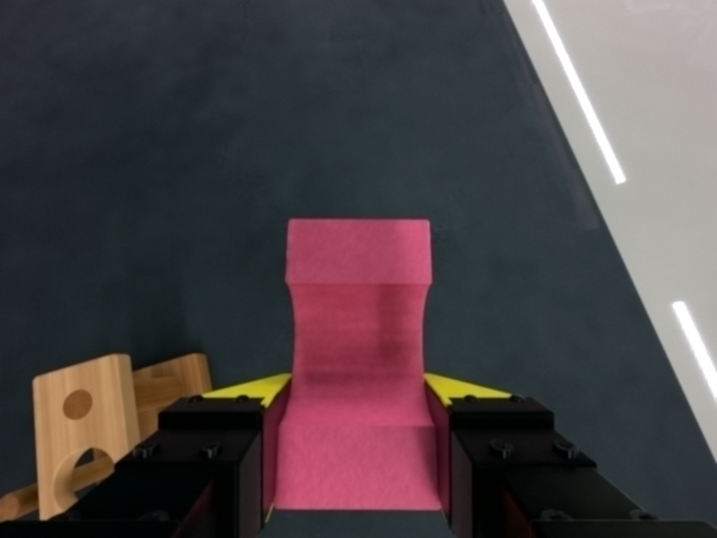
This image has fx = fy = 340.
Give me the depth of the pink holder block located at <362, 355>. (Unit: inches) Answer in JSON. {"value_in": 4.4}
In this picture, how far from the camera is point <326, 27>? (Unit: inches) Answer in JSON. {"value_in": 11.8}
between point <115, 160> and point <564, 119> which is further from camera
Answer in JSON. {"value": "point <564, 119>"}
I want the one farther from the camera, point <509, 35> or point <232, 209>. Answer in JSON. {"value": "point <509, 35>"}
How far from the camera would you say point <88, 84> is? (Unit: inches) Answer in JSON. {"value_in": 11.0}
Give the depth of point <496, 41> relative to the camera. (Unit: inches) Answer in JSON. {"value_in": 11.7}
